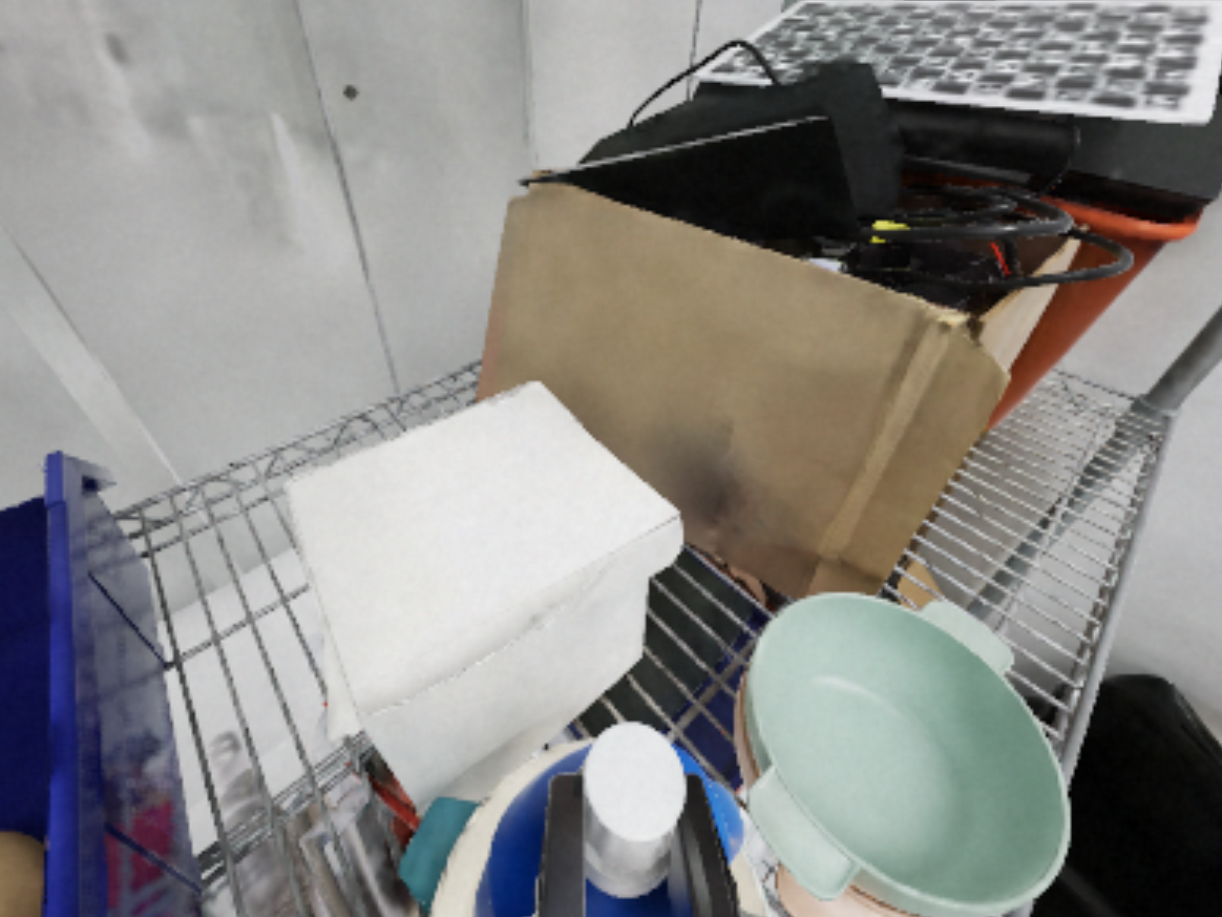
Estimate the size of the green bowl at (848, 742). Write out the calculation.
Actual size ≈ 12.1 cm
Opposite edges: (753, 756), (1055, 756)
Size in the image = 1055 - 753 = 302 px
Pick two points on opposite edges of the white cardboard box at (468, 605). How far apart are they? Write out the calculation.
Actual size ≈ 14.9 cm
Opposite edges: (324, 663), (679, 521)
Size in the image = sqrt((679 - 324)^2 + (663 - 521)^2) = 382 px
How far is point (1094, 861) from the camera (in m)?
0.63
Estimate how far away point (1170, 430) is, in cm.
48.7
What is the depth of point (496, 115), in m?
1.08
